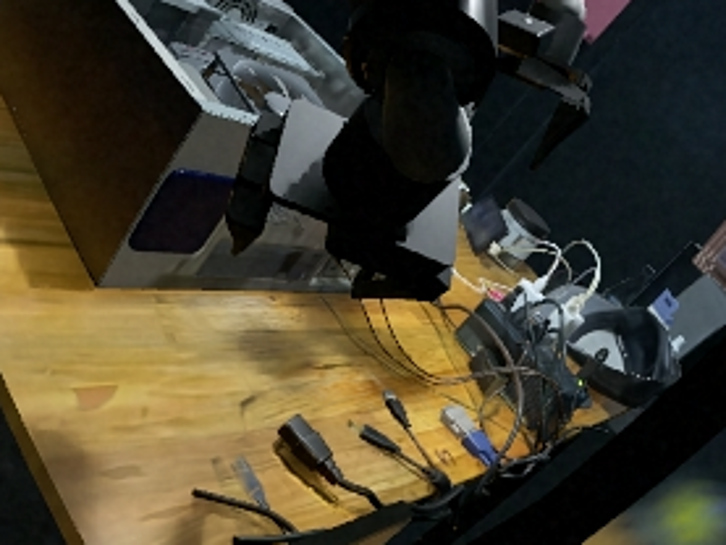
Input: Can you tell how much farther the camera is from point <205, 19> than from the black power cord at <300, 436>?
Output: It's 9 inches farther away.
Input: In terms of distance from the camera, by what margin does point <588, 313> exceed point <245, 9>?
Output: Roughly 11 inches.
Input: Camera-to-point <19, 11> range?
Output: It's 27 inches away.
